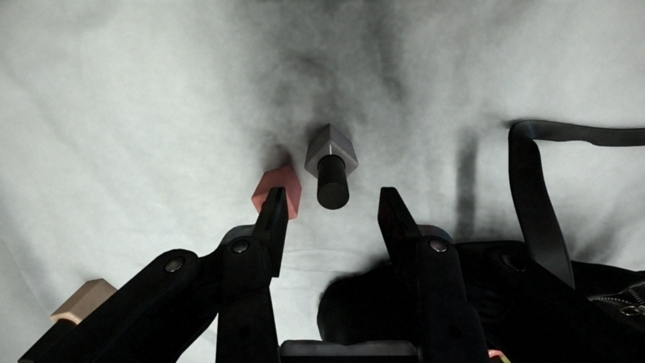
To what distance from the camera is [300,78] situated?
0.541ft

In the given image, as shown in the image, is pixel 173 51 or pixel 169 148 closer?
pixel 173 51

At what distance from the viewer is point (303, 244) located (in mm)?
236

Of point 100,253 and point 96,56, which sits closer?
point 96,56

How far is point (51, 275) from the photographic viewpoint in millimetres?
267

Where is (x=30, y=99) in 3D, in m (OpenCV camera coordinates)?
(-0.221, -0.062, 0.173)

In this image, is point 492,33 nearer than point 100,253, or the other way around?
point 492,33

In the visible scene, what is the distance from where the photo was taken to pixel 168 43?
155mm

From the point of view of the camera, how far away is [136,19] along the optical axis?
0.15m

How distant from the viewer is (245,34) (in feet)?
0.50

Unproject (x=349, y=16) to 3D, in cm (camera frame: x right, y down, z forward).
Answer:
(1.8, -10.6, 14.8)

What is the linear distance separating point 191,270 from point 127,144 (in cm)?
18.3

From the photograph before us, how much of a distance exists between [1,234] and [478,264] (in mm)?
393

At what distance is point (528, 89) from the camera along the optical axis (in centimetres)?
16.8

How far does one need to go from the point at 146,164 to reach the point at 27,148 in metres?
0.10

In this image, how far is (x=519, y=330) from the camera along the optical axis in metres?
0.07

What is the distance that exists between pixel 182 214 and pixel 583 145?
35.3 cm
